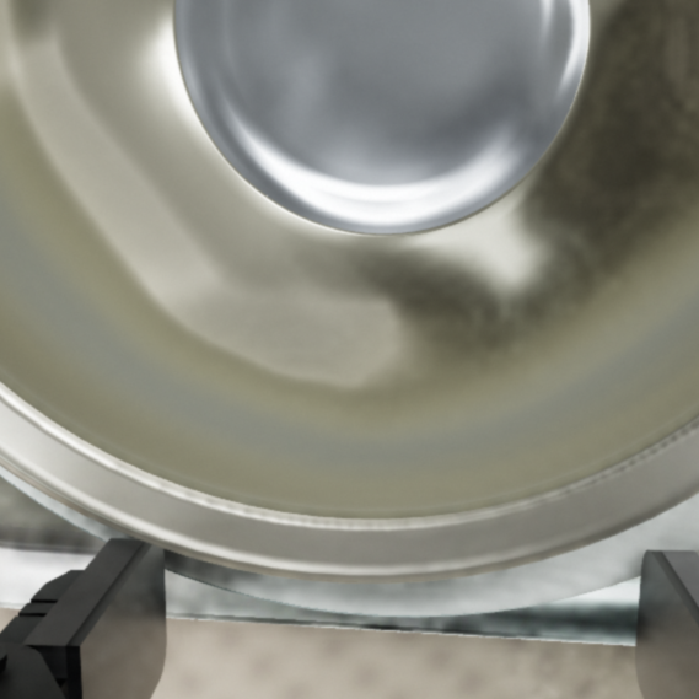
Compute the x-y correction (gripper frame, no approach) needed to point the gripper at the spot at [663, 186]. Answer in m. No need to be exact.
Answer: right by 0.04 metres / up by 0.06 metres
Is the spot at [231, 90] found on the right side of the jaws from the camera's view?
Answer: nope
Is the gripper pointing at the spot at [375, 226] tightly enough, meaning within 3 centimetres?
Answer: nope
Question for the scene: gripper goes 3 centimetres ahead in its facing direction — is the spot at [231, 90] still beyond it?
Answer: nope
